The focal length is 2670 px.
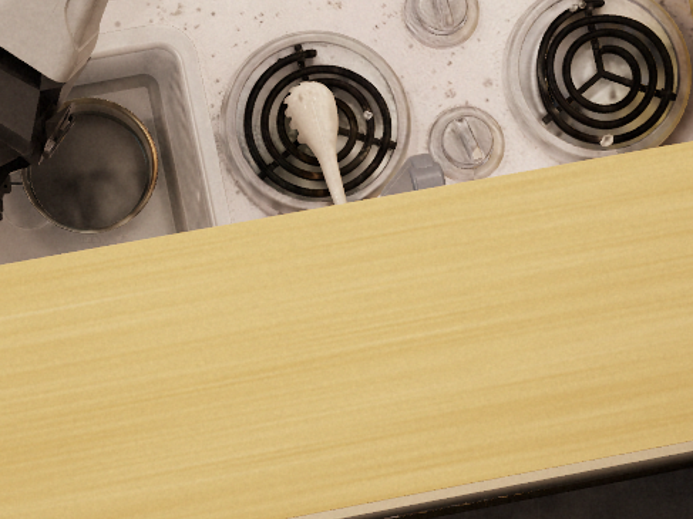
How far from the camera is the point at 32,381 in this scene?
4.451 ft

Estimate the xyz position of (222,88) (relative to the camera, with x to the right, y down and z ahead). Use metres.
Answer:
(-0.086, -0.118, 1.847)

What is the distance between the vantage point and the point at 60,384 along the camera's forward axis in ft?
4.46

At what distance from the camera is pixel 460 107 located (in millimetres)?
1861

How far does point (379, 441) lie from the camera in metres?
1.37

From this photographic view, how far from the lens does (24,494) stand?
4.425 feet

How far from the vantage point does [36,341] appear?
136.0cm

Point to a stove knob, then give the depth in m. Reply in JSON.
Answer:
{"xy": [471, 140], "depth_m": 1.841}

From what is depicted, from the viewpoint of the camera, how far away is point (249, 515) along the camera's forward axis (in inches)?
53.56

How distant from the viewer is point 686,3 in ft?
6.21

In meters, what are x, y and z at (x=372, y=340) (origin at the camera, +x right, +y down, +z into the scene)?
(0.013, 0.042, 1.380)

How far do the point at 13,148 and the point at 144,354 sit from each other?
0.30m

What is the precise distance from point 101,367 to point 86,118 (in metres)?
0.56

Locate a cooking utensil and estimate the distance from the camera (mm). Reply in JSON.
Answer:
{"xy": [303, 111], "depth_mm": 1808}

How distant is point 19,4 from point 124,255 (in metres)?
0.26

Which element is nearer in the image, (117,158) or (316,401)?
(316,401)

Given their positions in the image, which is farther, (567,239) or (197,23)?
(197,23)

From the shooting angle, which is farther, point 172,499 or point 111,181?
point 111,181

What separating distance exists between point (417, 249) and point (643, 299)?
0.399 feet
